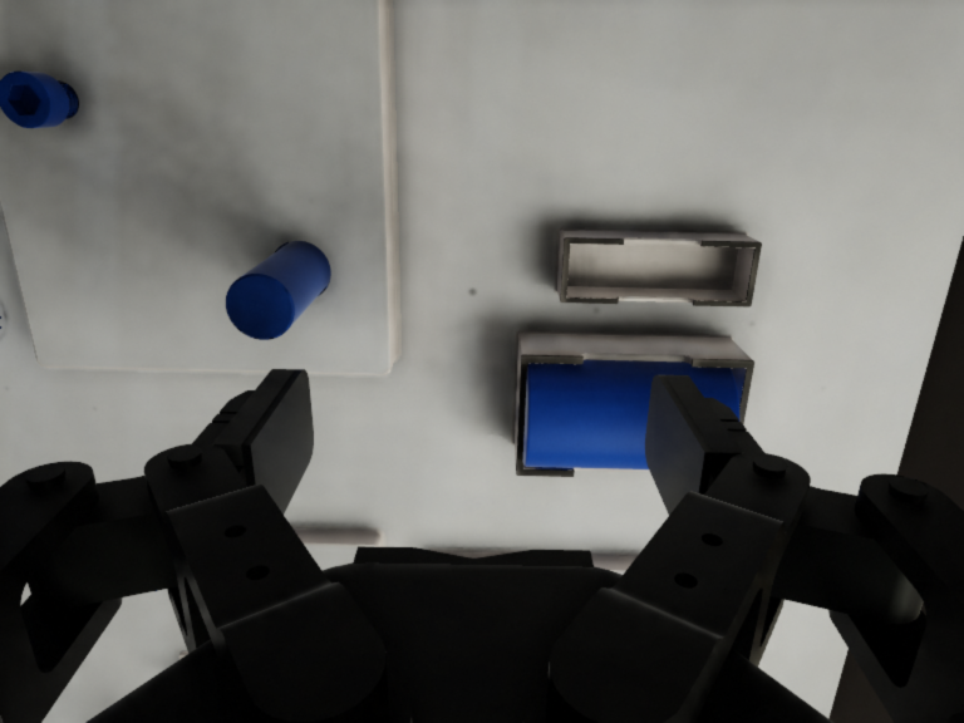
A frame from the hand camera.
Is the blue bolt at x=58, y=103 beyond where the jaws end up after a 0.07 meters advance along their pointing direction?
No.
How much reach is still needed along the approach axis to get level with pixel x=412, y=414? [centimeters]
Still 5.8 centimeters.
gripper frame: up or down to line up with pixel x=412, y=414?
In the gripper's own frame, the vertical direction toward pixel x=412, y=414 is down.
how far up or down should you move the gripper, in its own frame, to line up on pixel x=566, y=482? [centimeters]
The gripper's vertical error to pixel x=566, y=482, expressed in its own frame, is 5.6 centimeters down.
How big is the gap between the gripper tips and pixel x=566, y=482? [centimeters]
Pixel x=566, y=482 is 8.5 centimeters away.
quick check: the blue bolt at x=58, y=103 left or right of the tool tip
Left!
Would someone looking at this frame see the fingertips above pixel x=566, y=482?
Yes.
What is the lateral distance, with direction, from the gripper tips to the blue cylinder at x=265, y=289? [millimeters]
Estimate: 49 millimeters to the left.
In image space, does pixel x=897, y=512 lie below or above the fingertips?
Pixel x=897, y=512 appears below the fingertips in the picture.
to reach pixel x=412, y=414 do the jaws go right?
No.
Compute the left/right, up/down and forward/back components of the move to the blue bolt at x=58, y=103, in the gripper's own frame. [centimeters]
You'd move 10.2 centimeters to the left, 6.4 centimeters up and 3.4 centimeters forward.
